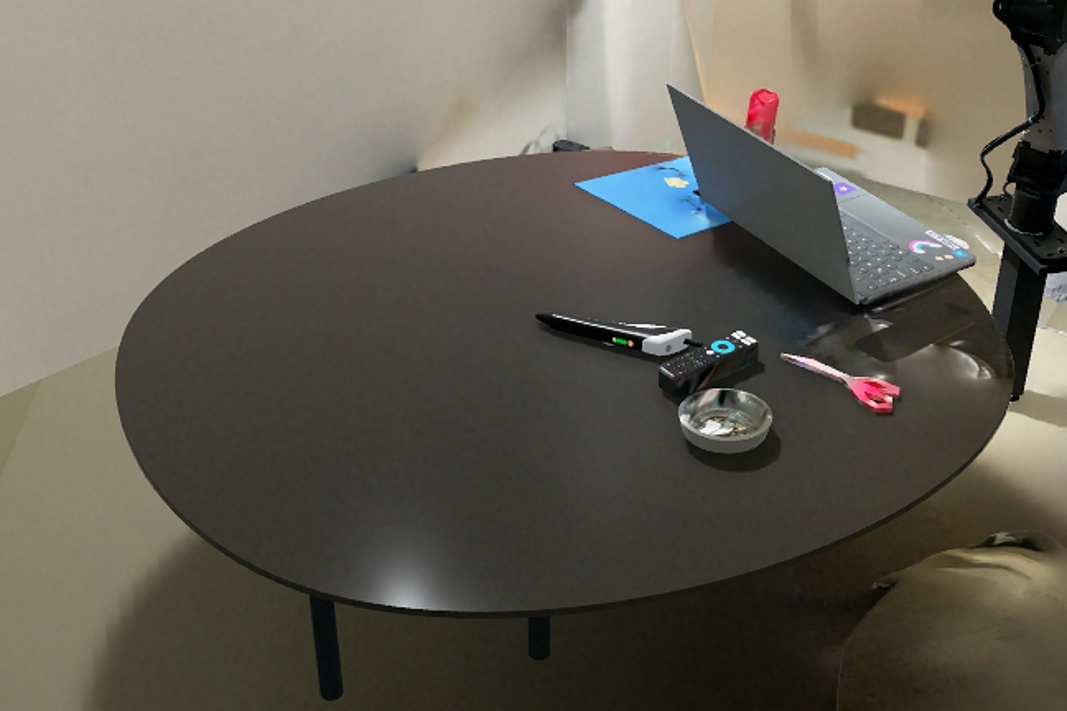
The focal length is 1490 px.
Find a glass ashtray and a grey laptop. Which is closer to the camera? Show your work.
Glass ashtray: at (740, 420), depth: about 166.5 cm
Grey laptop: at (838, 254), depth: about 184.0 cm
Comparison: 166.5 < 184.0
Closer: glass ashtray
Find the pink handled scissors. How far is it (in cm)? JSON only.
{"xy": [865, 387], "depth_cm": 172.9}
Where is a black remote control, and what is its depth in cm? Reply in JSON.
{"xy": [697, 372], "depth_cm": 171.4}
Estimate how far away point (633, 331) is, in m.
1.787
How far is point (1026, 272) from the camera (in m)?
2.213
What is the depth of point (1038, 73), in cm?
198.9
